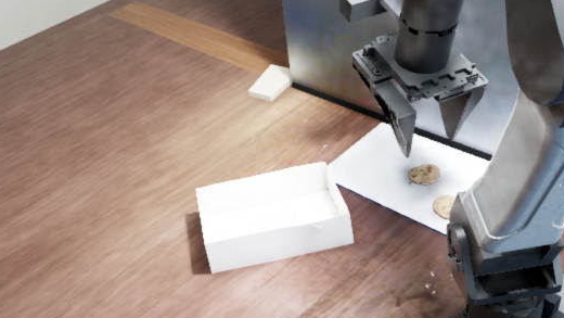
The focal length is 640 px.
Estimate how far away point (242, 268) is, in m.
0.743
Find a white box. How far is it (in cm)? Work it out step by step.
Location: (229, 237)
Opposite edges: (202, 231), (343, 200)
Size in the image = sqrt((343 - 202)^2 + (231 - 200)^2) = 144 px
True size: about 17.9 cm
Distance from the camera = focal length * true size / size in the image = 640 * 17.9 / 144 = 79.6 cm
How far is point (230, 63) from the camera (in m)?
1.162
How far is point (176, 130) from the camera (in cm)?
100.8
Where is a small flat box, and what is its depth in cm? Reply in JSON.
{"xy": [272, 89], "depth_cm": 104.1}
